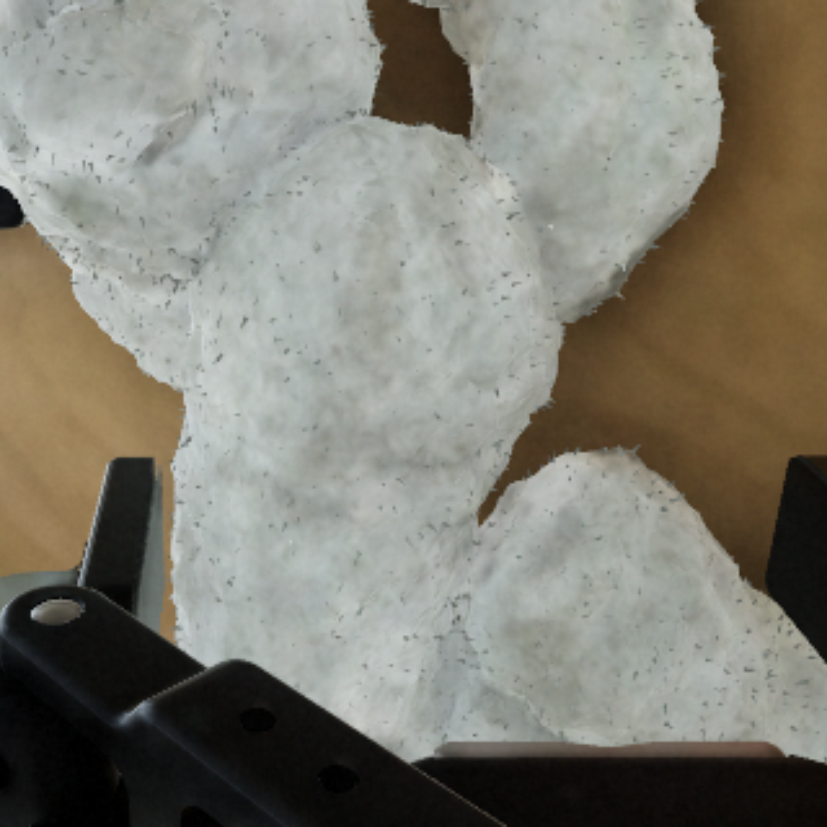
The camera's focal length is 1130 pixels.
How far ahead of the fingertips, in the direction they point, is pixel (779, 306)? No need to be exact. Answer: 3 centimeters
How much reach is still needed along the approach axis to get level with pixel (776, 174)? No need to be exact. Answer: 3 centimeters
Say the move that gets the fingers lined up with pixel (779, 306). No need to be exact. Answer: Right 6 centimeters, then up 2 centimeters
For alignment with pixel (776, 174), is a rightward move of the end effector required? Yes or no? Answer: Yes
